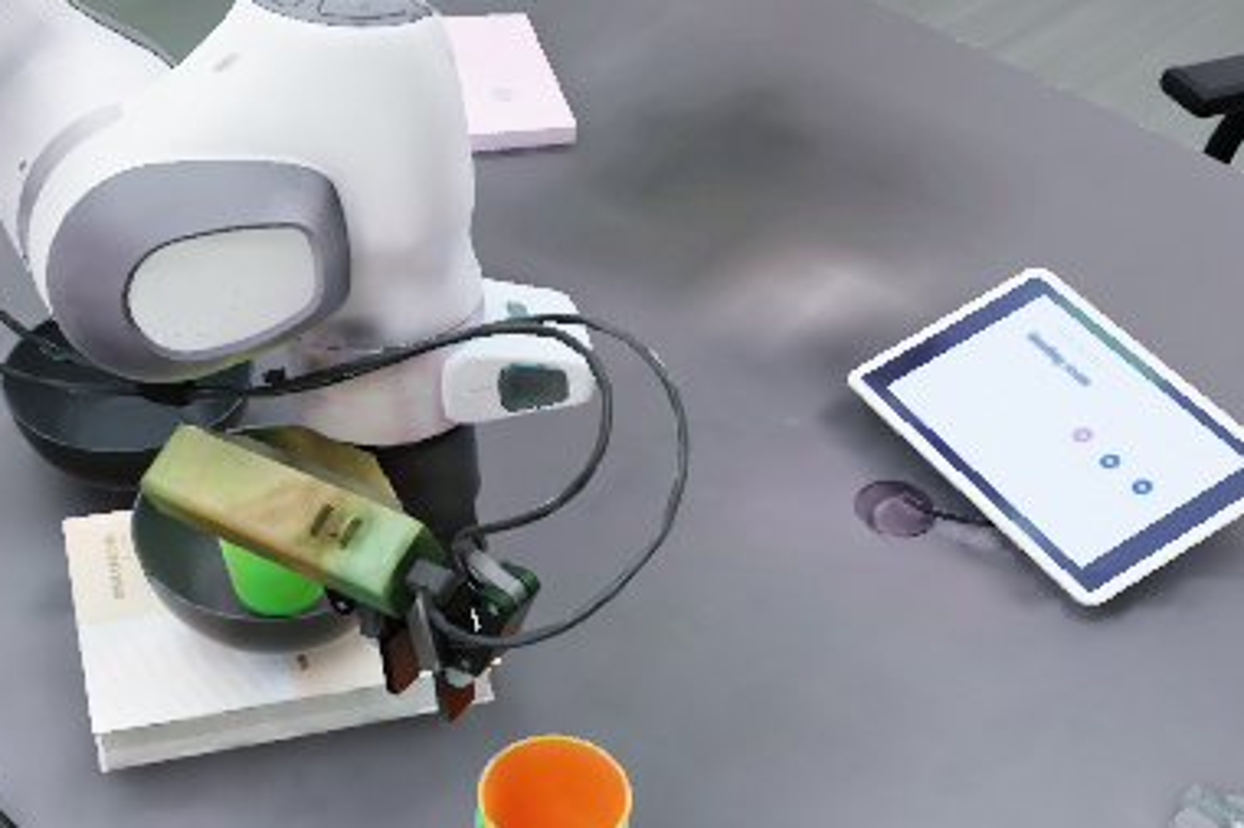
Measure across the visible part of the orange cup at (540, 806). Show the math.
Real size ≈ 8.0 cm
Edge pixels: (477, 806), (631, 806)
Apparent size = 631 − 477 = 154 px
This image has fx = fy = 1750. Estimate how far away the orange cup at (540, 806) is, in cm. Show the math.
Depth = focal length × real size / apparent size = 1750 × 8.0 / 154 = 90.9 cm
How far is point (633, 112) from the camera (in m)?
1.59
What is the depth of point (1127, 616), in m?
1.18
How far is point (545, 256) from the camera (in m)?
1.43
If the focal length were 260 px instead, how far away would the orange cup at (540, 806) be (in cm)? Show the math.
Depth = focal length × real size / apparent size = 260 × 8.0 / 154 = 13.5 cm
